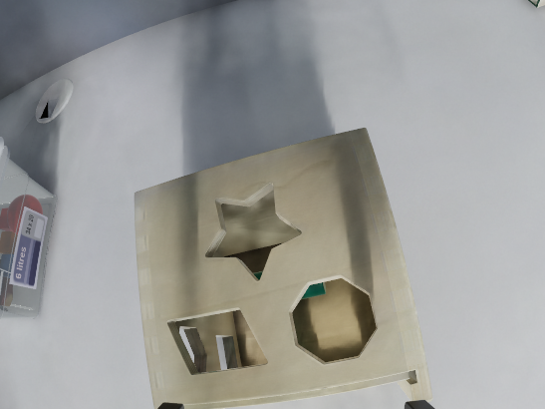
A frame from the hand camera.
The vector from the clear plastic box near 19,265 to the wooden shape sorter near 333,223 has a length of 36.5 cm.
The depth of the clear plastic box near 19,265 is 33.5 cm.
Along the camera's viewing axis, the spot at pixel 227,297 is 17.0 cm out.
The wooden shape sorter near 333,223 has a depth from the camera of 17.1 cm.
